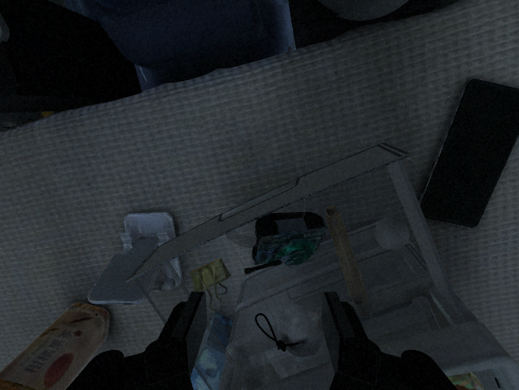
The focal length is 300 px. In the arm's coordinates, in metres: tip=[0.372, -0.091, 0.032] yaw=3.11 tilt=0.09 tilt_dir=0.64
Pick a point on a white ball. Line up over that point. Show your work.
White ball: pixel (393, 239)
Spot straight below the gripper: (270, 256)
Error right in the picture ≈ 0.089 m
Error up in the picture ≈ 0.011 m
Picture right, in the arm's axes = (cos(yaw), sin(yaw)) = (cos(3.11), sin(3.11)) = (-1.000, 0.032)
Picture up, in the arm's axes = (-sin(yaw), cos(yaw)) = (-0.032, -1.000)
Move = error right × picture right + error up × picture up = 0.089 × (-1.000, 0.032) + 0.011 × (-0.032, -1.000) = (-0.089, -0.008) m
Target = tip + move = (0.372, -0.091) + (-0.089, -0.008) = (0.283, -0.099) m
Length of the move = √((-0.089)² + (-0.008)²) = 0.089 m
Lined up to begin with (within 0.02 m)? 0.089 ≥ 0.02, so no
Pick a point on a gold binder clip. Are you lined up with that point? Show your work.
Gold binder clip: pixel (209, 275)
Spot straight below the gripper: (270, 256)
Error right in the picture ≈ -0.054 m
Error up in the picture ≈ -0.036 m
Picture right, in the arm's axes = (cos(yaw), sin(yaw)) = (cos(3.11), sin(3.11)) = (-1.000, 0.032)
Picture up, in the arm's axes = (-sin(yaw), cos(yaw)) = (-0.032, -1.000)
Move = error right × picture right + error up × picture up = -0.054 × (-1.000, 0.032) + (-0.036) × (-0.032, -1.000) = (0.055, 0.034) m
Target = tip + move = (0.372, -0.091) + (0.055, 0.034) = (0.427, -0.057) m
Length of the move = √(0.055² + 0.034²) = 0.065 m
Lined up (within 0.02 m)? 0.065 ≥ 0.02, so no
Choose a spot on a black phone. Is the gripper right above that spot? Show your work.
Black phone: pixel (471, 146)
Spot straight below the gripper: (270, 256)
Error right in the picture ≈ 0.218 m
Error up in the picture ≈ 0.060 m
Picture right, in the arm's axes = (cos(yaw), sin(yaw)) = (cos(3.11), sin(3.11)) = (-1.000, 0.032)
Picture up, in the arm's axes = (-sin(yaw), cos(yaw)) = (-0.032, -1.000)
Move = error right × picture right + error up × picture up = 0.218 × (-1.000, 0.032) + 0.060 × (-0.032, -1.000) = (-0.220, -0.053) m
Target = tip + move = (0.372, -0.091) + (-0.220, -0.053) = (0.152, -0.144) m
Length of the move = √((-0.220)² + (-0.053)²) = 0.226 m
Lined up (within 0.02 m)? 0.226 ≥ 0.02, so no
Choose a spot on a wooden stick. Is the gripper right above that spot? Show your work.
Wooden stick: pixel (357, 281)
Spot straight below the gripper: (270, 256)
Error right in the picture ≈ 0.069 m
Error up in the picture ≈ -0.032 m
Picture right, in the arm's axes = (cos(yaw), sin(yaw)) = (cos(3.11), sin(3.11)) = (-1.000, 0.032)
Picture up, in the arm's axes = (-sin(yaw), cos(yaw)) = (-0.032, -1.000)
Move = error right × picture right + error up × picture up = 0.069 × (-1.000, 0.032) + (-0.032) × (-0.032, -1.000) = (-0.068, 0.034) m
Target = tip + move = (0.372, -0.091) + (-0.068, 0.034) = (0.304, -0.057) m
Length of the move = √((-0.068)² + 0.034²) = 0.076 m
Lined up (within 0.02 m)? 0.076 ≥ 0.02, so no
